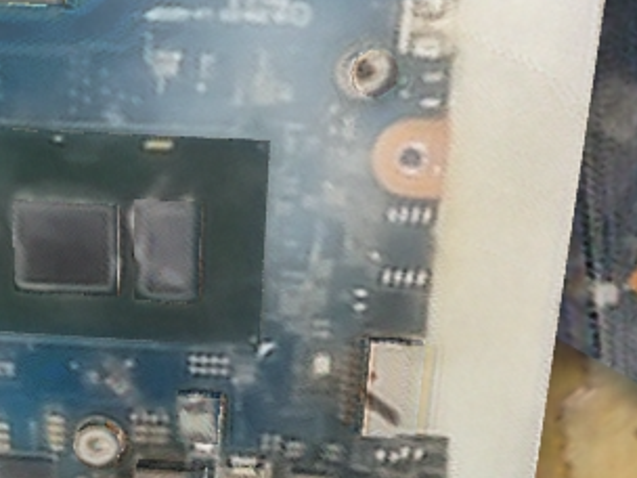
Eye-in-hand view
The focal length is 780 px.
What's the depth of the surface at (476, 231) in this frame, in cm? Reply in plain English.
That's 9.3 cm.
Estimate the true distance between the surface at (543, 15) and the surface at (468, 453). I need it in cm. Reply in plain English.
approx 5.2 cm
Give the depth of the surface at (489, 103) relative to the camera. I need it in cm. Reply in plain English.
Its depth is about 9.0 cm.
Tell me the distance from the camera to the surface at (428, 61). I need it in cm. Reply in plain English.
Close to 8.9 cm.
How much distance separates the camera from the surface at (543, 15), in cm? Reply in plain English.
Roughly 8.8 cm.
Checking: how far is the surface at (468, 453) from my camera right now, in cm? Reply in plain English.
I'd say 9.9 cm.
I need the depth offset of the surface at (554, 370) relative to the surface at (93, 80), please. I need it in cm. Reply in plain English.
Roughly 2.3 cm farther from the camera.
